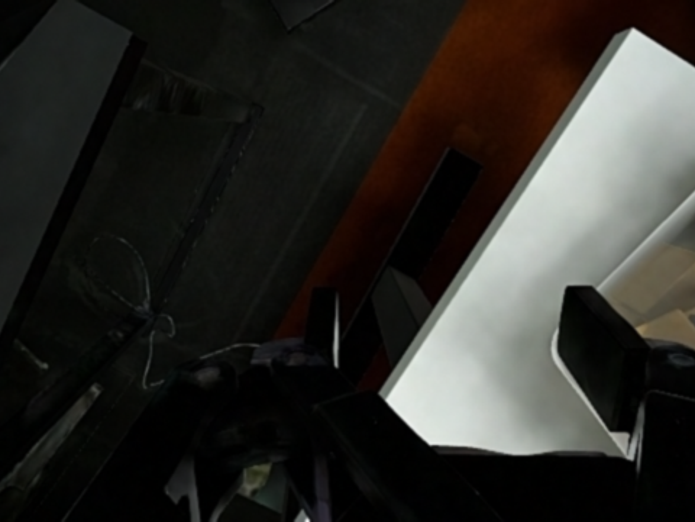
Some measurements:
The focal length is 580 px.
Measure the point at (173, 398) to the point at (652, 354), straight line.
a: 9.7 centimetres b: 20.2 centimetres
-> a
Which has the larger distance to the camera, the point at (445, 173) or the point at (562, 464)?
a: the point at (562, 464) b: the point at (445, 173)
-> b
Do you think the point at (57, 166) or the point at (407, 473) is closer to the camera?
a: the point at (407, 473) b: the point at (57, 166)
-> a
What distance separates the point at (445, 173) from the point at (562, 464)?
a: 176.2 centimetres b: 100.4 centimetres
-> b
